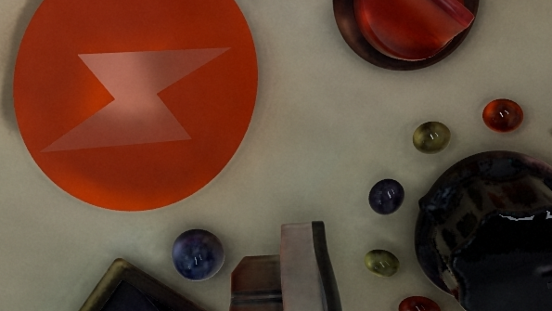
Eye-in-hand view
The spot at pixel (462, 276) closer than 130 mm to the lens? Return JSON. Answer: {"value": false}
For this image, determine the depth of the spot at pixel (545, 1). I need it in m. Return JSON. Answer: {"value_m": 0.172}
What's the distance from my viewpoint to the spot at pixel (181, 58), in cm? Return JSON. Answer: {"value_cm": 17.3}
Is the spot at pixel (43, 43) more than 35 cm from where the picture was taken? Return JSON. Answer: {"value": false}
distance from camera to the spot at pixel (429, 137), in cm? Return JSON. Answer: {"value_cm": 17.7}
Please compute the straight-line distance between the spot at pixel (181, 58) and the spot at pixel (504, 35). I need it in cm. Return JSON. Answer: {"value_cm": 5.2}
